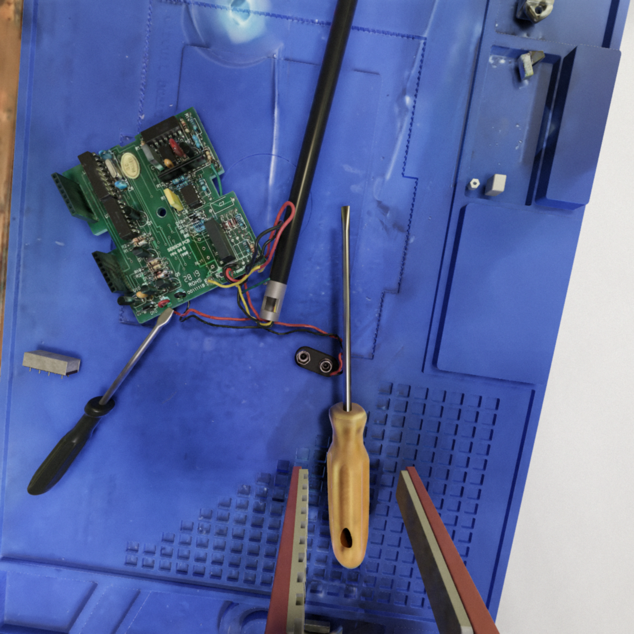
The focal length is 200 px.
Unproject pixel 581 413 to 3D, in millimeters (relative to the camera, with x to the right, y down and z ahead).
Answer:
(150, 55, 112)

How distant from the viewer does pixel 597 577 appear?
0.384 feet

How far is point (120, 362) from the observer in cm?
10.8

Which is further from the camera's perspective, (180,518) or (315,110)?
(180,518)

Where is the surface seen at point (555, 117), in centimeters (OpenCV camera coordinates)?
(11.8, -9.8, 9.7)

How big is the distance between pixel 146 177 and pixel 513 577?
30.4cm

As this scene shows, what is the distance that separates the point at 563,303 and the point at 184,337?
0.653 ft

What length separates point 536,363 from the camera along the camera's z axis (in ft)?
0.334

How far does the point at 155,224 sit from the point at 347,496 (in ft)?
0.533

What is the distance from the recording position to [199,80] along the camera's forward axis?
100 mm

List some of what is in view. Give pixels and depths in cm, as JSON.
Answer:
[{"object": "green circuit board", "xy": [148, 241], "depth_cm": 10.0}, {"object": "yellow screwdriver", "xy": [349, 529], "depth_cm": 9.2}, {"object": "black handled small screwdriver", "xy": [66, 448], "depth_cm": 10.0}, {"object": "small beige component", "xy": [55, 367], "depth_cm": 10.2}, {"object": "black battery snap", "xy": [310, 362], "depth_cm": 10.5}, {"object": "long black rod", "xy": [323, 90], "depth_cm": 8.8}]

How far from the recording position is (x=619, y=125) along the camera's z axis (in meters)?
0.103

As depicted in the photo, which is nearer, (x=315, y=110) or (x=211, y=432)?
(x=315, y=110)

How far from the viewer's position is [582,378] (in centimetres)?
11.1

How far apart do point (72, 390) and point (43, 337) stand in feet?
0.107

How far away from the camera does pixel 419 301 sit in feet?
0.347

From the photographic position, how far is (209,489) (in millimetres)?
112
